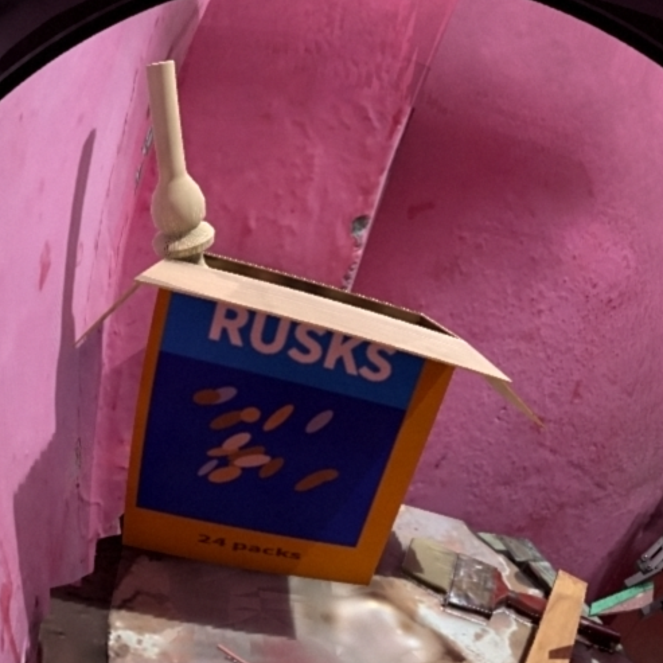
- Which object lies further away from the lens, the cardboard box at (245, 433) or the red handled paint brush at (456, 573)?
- The red handled paint brush is further.
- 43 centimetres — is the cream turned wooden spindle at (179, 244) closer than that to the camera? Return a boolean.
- True
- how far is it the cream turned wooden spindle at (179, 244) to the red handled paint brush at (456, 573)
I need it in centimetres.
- I'd say 38.0 centimetres.
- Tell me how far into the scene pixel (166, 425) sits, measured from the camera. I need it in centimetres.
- That's 34.9 centimetres.
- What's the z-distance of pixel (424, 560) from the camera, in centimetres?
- 44.9 centimetres or so.
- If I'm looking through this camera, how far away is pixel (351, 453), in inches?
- Pixel (351, 453) sits about 14.6 inches away.
